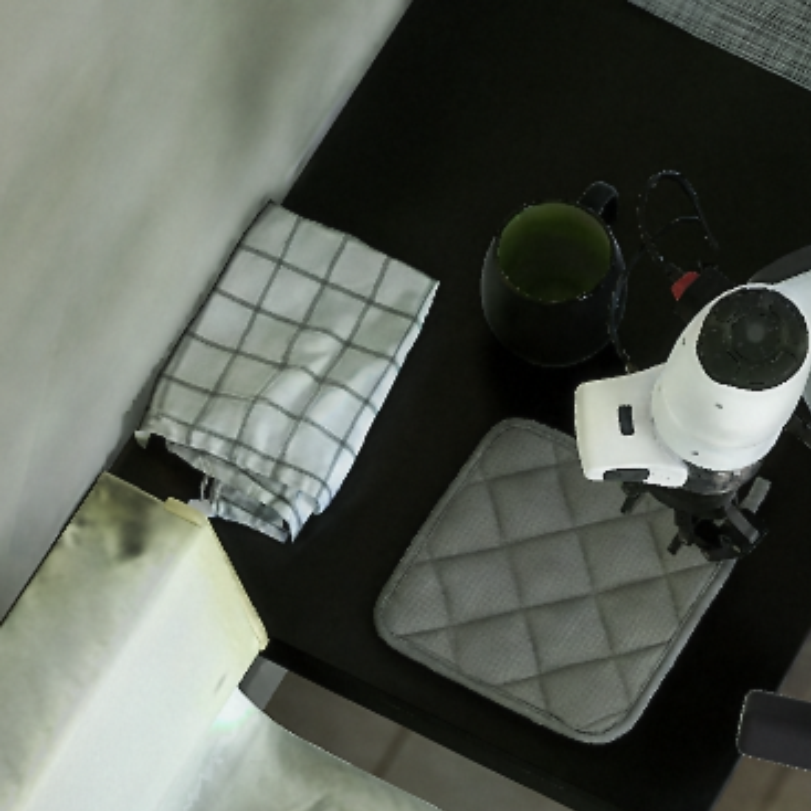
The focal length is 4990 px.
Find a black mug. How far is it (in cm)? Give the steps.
Pixel: (527, 299)
Opposite edges: (553, 198), (553, 366)
Size in the image = 366 - 198 = 168 px
Physical size ≈ 12.1 cm
Distance = focal length · physical size / size in the image = 4990 · 12.1 / 168 = 359.4 cm
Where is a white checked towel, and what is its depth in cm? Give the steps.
Pixel: (259, 336)
Opposite edges: (185, 328), (370, 422)
Size in the image = √((370 - 185)² + (422 - 328)²) = 208 px
Physical size ≈ 15.2 cm
Distance = focal length · physical size / size in the image = 4990 · 15.2 / 208 = 364.7 cm
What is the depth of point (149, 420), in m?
3.571
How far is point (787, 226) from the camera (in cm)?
370.9
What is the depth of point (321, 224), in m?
3.653
